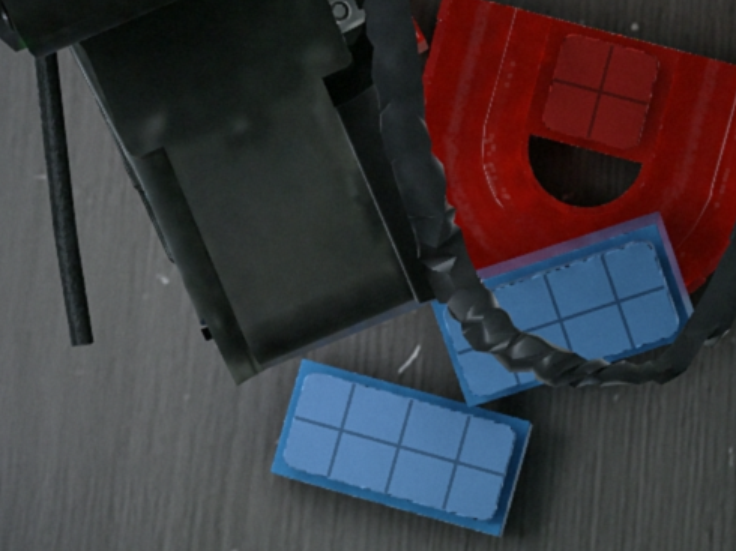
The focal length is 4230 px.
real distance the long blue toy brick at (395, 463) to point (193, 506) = 6.3cm
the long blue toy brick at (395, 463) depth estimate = 112.8cm
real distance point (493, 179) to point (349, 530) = 10.4cm
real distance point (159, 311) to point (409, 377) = 7.1cm
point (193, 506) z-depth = 115.6cm
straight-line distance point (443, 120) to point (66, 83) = 10.6cm
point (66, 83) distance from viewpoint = 116.7cm
